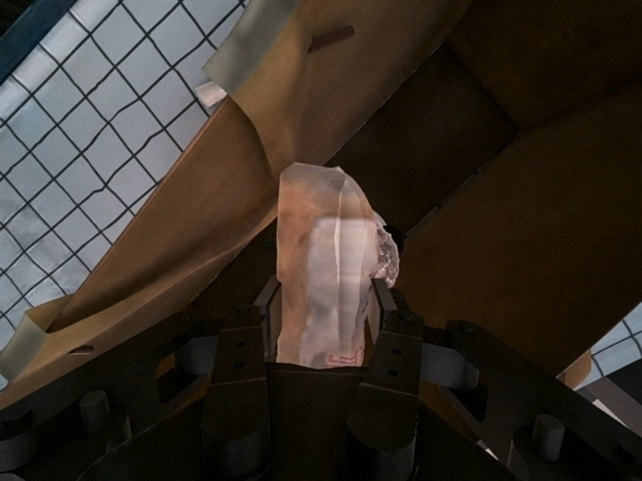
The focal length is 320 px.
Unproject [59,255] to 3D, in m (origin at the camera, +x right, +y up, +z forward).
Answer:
(-0.324, -0.018, 0.398)

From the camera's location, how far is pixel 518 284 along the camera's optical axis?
142mm

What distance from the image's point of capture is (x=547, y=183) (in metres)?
0.183

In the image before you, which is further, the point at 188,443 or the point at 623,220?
the point at 623,220

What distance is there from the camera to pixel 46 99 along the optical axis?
0.354 m

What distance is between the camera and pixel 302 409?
71mm

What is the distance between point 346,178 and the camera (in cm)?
13.8

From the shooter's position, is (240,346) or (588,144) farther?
(588,144)

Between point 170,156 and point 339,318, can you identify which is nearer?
point 339,318

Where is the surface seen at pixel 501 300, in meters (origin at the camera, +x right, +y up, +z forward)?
(0.081, -0.027, 0.144)

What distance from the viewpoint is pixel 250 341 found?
3.42 inches

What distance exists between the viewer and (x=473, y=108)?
1.064ft

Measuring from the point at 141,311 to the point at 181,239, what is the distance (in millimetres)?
74

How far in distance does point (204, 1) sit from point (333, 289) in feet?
1.127

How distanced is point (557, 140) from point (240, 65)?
231 mm

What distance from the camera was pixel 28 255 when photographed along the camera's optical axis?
15.65 inches

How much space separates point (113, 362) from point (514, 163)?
29.0 cm
